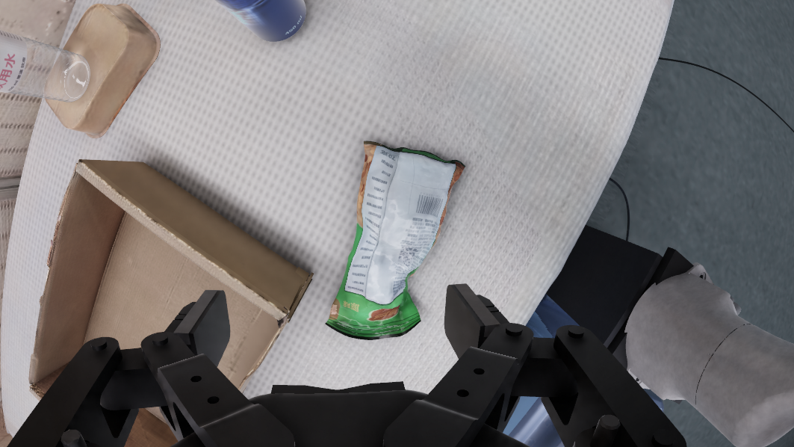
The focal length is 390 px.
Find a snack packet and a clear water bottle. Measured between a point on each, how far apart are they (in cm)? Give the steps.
Snack packet: pixel (395, 210), depth ~ 36.8 cm
Clear water bottle: pixel (0, 72), depth ~ 23.9 cm
Offset in the image plane ~ 38.8 cm
Depth offset = 36.8 - 23.9 = 12.9 cm
Straight-line distance = sqrt(offset in the image plane**2 + depth offset**2) = sqrt(38.8**2 + 12.9**2) = 40.9 cm
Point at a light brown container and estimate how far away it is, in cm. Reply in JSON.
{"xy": [117, 45], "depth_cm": 36.5}
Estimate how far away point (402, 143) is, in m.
0.40
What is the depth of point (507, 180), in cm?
39.5
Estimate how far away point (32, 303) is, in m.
0.48
